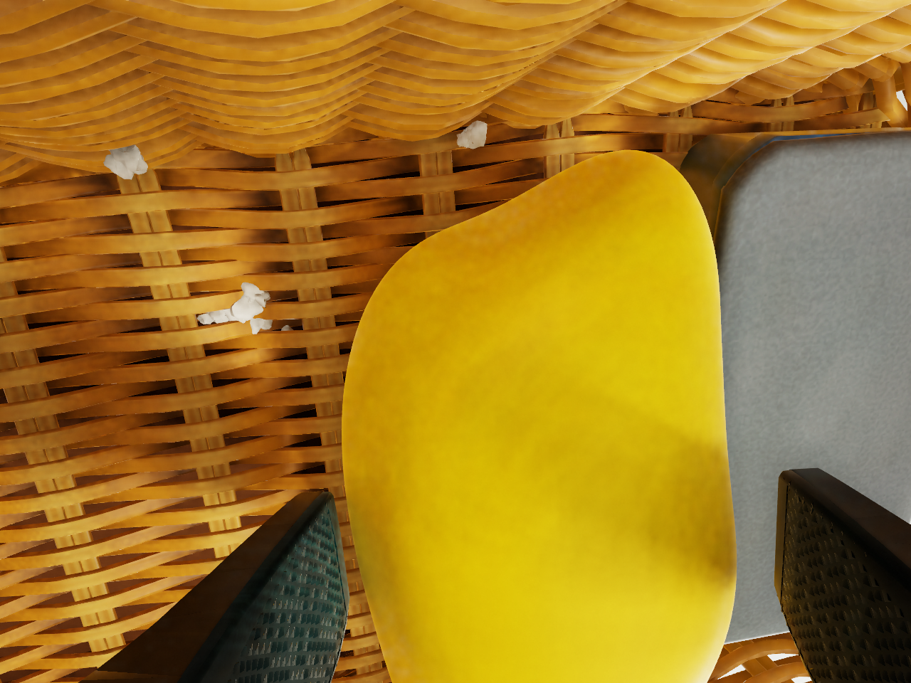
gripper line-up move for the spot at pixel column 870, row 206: 52 mm to the right, 49 mm up.
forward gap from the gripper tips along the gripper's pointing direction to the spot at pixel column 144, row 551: 8 mm.
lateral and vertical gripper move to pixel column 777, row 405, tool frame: 43 mm to the right, 12 mm up.
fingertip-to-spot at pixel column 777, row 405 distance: 51 mm.
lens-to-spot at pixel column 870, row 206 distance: 116 mm.
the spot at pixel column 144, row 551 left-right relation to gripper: Left.
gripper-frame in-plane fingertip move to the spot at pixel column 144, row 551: 73 mm to the left, 12 mm down.
